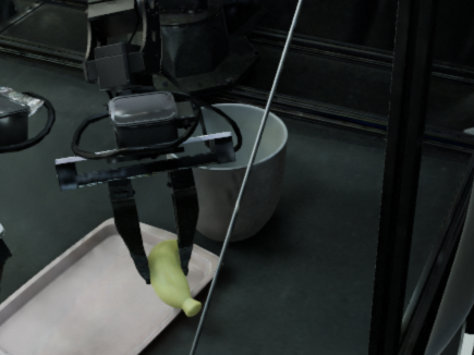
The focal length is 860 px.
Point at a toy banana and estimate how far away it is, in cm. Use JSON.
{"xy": [165, 258], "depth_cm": 75.4}
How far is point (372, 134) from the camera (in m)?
1.06
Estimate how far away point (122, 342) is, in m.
0.79
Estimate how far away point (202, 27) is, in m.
1.09
